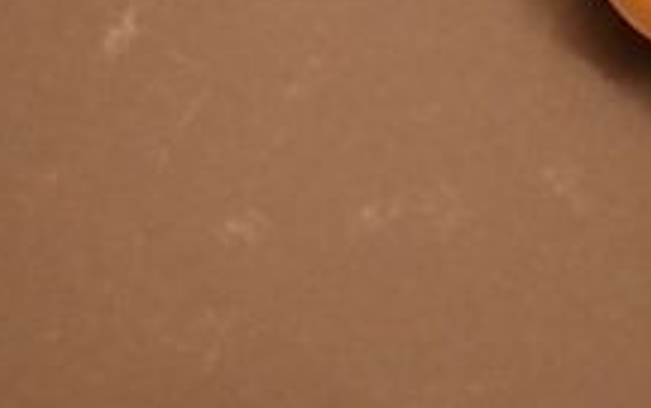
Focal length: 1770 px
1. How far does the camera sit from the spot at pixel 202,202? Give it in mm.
Around 314 mm.
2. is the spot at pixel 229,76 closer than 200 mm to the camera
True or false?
false
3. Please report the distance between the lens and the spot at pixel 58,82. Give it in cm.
About 31.4 cm from the camera.
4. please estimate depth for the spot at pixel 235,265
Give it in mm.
The camera is 314 mm from the spot at pixel 235,265.
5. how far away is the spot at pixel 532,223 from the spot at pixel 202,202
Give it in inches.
approx 2.3 in
